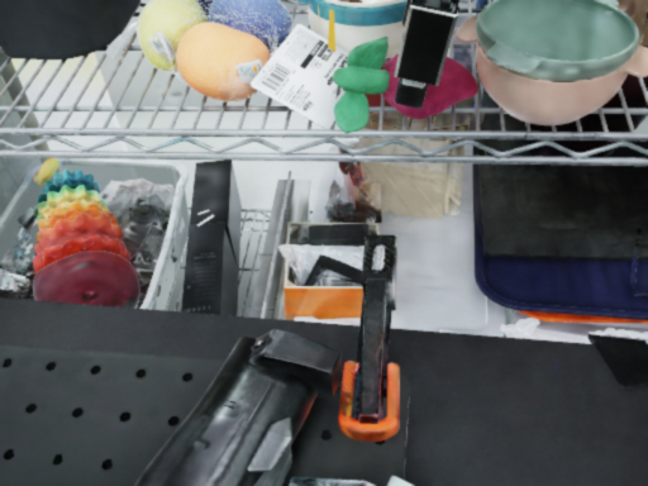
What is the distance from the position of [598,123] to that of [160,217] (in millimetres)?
727

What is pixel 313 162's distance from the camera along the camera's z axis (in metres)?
1.715

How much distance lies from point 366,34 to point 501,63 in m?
0.160

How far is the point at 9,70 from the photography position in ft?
3.899

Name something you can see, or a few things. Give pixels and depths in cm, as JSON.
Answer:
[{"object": "navy rounded rectangular slab", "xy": [524, 285], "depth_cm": 92.5}, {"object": "bowl", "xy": [576, 103], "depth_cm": 52.4}, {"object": "rainbow toy", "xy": [74, 236], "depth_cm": 105.3}]

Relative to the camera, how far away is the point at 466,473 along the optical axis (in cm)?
32.8

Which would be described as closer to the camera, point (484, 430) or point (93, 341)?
point (484, 430)

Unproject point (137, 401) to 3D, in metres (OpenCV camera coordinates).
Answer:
(-0.095, 0.080, 0.355)

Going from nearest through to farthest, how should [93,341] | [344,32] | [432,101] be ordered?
[93,341], [432,101], [344,32]

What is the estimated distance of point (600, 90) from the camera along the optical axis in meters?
0.520

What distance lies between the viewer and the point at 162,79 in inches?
73.51

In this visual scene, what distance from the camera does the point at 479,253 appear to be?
0.968 meters

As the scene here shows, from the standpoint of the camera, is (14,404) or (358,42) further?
(358,42)

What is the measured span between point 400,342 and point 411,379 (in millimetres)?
24

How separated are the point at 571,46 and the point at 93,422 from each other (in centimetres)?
47.8

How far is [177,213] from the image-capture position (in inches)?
47.61

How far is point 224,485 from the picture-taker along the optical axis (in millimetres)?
282

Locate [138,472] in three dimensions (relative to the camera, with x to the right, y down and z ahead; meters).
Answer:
(-0.087, 0.108, 0.328)
